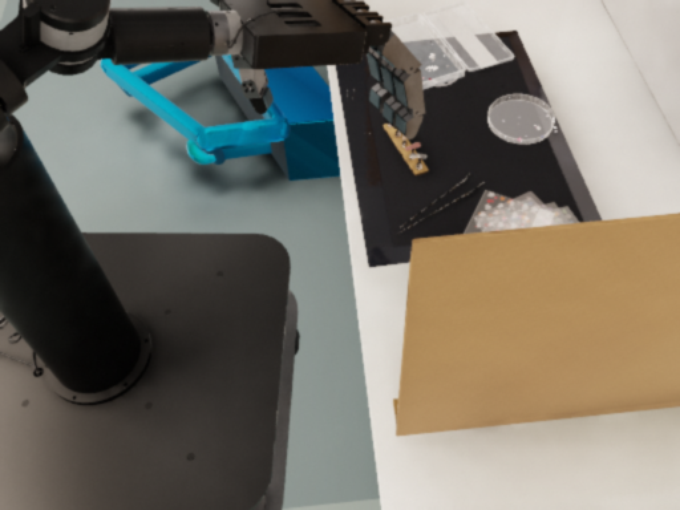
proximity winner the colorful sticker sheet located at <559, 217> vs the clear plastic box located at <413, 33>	The colorful sticker sheet.
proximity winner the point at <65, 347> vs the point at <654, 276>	The point at <654, 276>.
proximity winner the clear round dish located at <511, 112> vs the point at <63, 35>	The point at <63, 35>.
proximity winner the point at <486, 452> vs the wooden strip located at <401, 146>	The point at <486, 452>.
